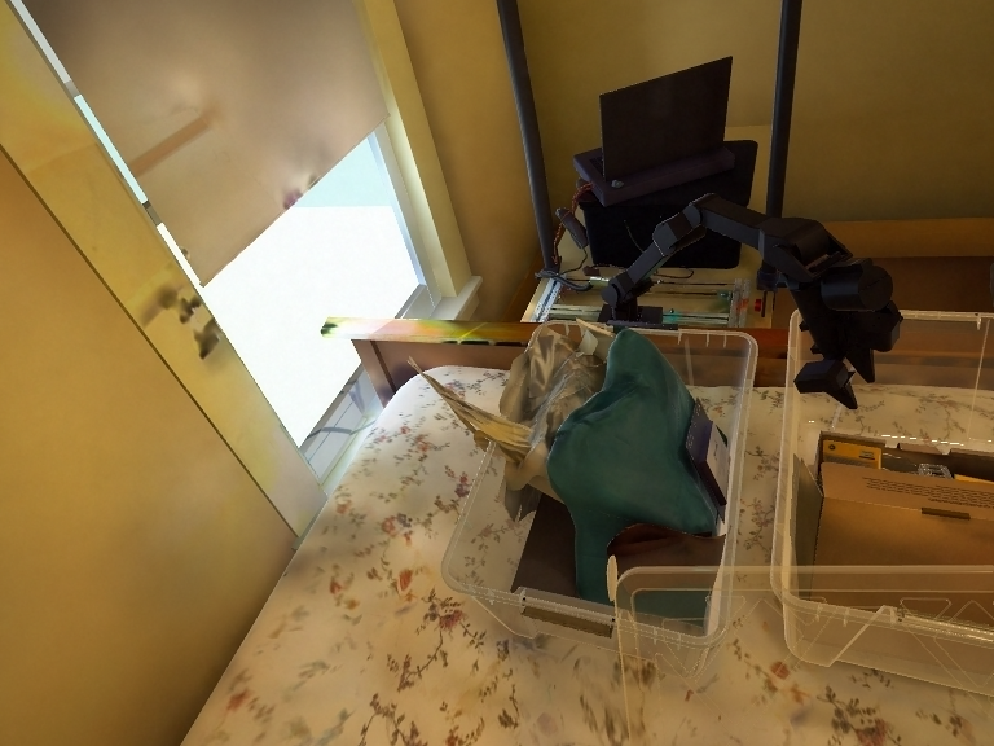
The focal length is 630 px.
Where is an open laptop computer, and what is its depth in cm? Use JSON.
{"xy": [665, 130], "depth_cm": 158.3}
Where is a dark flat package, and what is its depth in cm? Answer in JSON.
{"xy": [707, 465], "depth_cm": 97.6}
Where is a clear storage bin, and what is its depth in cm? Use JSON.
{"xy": [485, 549], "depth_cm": 102.1}
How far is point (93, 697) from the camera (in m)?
1.171
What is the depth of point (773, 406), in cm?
126.0
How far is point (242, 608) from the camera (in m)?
1.491
